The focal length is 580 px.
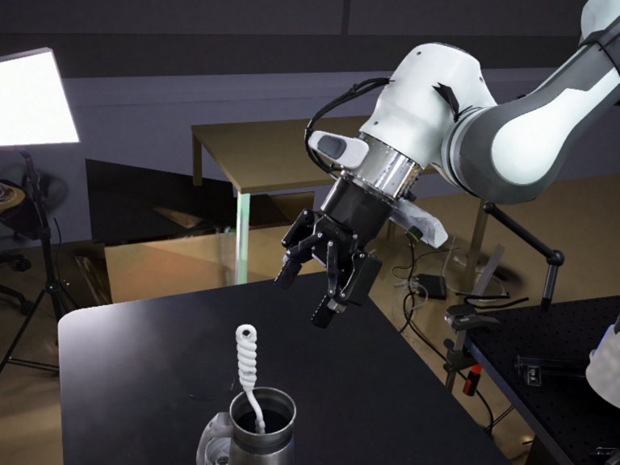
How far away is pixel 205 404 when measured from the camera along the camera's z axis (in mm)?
1037

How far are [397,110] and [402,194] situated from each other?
0.094 metres

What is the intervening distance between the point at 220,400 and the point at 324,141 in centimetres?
60.0

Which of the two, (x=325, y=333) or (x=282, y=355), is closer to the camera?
(x=282, y=355)

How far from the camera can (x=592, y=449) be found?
94.3 centimetres

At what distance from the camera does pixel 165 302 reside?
1308 millimetres

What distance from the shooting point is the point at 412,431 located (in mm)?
1016

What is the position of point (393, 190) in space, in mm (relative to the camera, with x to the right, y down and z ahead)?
(93, -47, 639)

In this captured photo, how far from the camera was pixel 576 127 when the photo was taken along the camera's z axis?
0.563 metres

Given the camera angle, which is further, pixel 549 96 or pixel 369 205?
pixel 369 205

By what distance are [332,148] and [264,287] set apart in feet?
2.584

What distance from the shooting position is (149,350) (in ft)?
3.794

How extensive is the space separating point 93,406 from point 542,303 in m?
0.955

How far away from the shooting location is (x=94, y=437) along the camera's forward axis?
954 millimetres

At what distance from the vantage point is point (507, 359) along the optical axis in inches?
44.62

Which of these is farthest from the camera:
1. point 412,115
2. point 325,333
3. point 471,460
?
point 325,333

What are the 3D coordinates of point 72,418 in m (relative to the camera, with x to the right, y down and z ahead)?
(-0.407, 0.319, 0.987)
